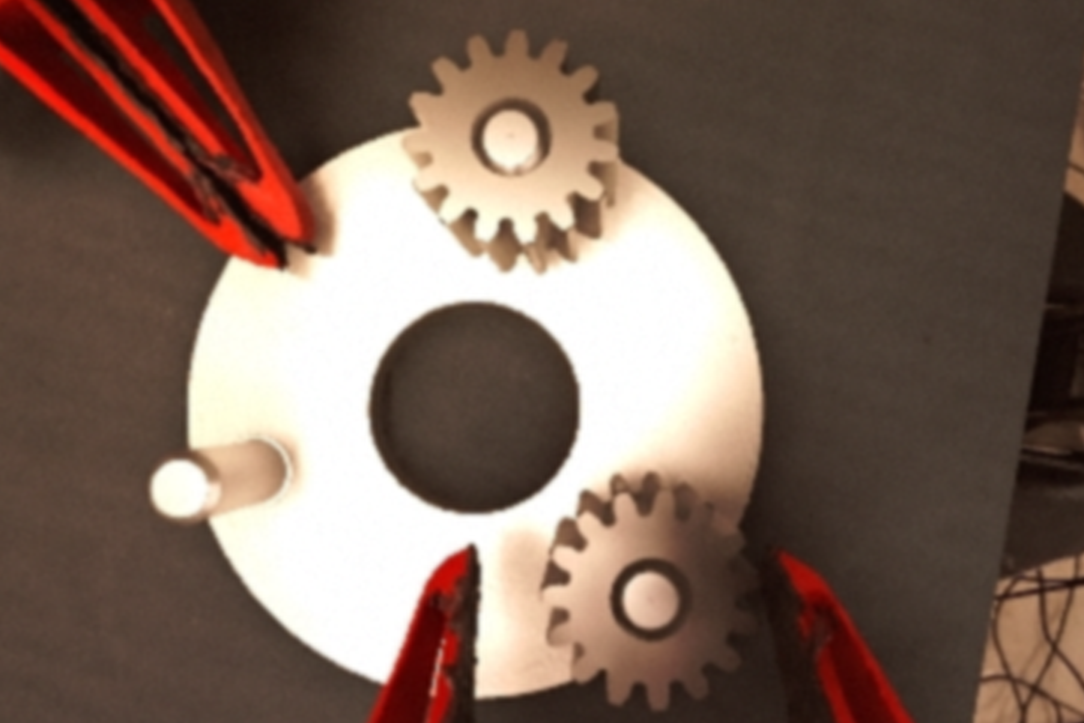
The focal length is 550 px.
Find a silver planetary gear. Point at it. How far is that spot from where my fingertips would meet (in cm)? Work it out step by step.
Where the fingertips would meet: pixel (627, 559), depth ~ 11.3 cm
Silver planetary gear: pixel (583, 548), depth ~ 10.6 cm
Forward = object depth - fingertip depth = 10.6 - 11.3 = -0.7 cm
Right of the fingertips ~ -0.9 cm
Down from the fingertips ~ -0.4 cm
Total distance = sqrt(forward**2 + right**2 + down**2) = sqrt((-0.7)**2 + (-0.9)**2 + (-0.4)**2) = 1.2 cm
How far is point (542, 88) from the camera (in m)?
0.105
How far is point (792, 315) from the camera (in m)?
0.138
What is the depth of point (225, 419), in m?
0.131
